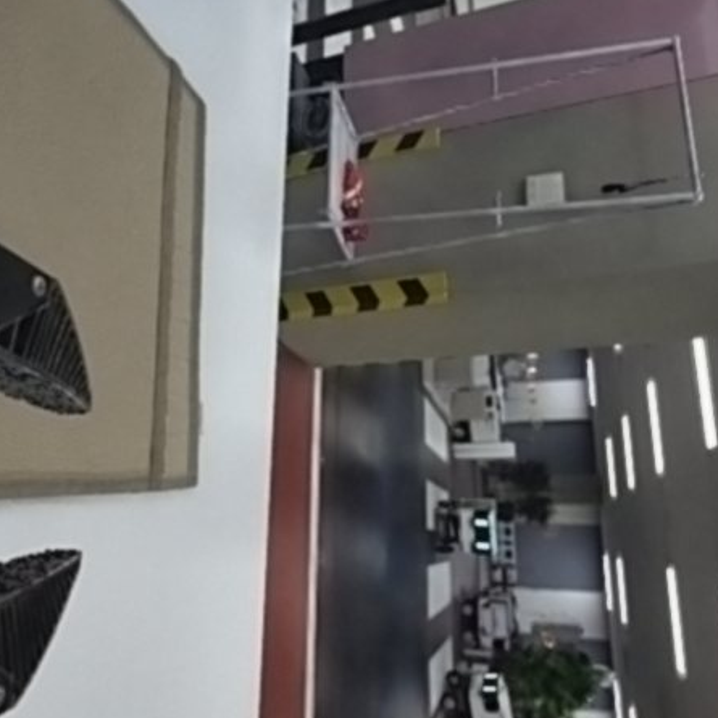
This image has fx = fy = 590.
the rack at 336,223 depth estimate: 201 cm
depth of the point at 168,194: 44 cm
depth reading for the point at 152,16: 45 cm
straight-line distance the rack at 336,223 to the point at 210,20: 147 cm
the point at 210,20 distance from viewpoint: 54 cm
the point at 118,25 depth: 40 cm
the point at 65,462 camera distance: 31 cm
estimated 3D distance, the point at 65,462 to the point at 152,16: 34 cm
